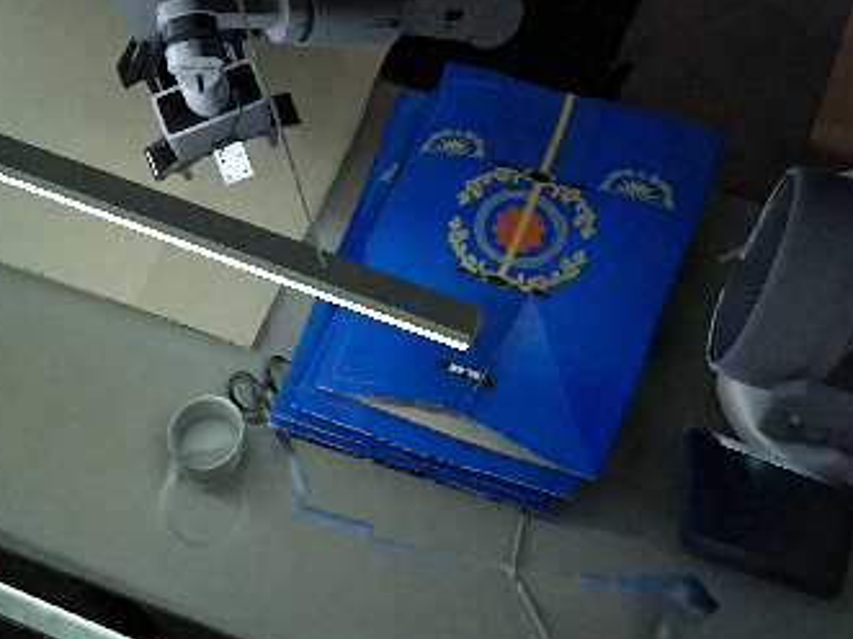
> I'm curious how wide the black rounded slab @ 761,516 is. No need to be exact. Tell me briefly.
The physical width of the black rounded slab @ 761,516 comes out to 0.1 metres.
